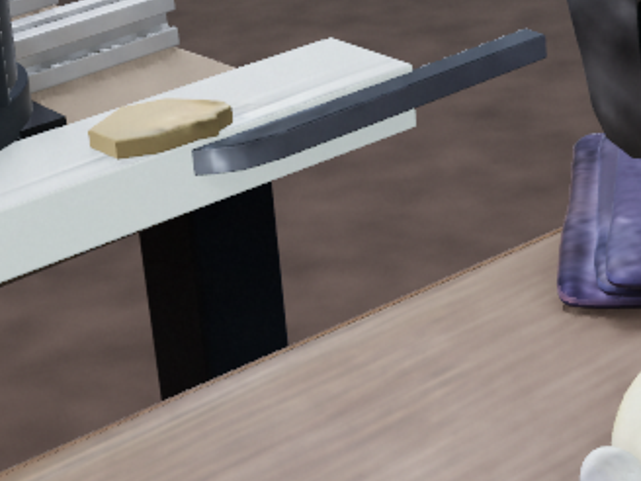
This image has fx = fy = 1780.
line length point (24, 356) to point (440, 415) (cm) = 152.6
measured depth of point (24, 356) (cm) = 185.8
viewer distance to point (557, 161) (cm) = 220.8
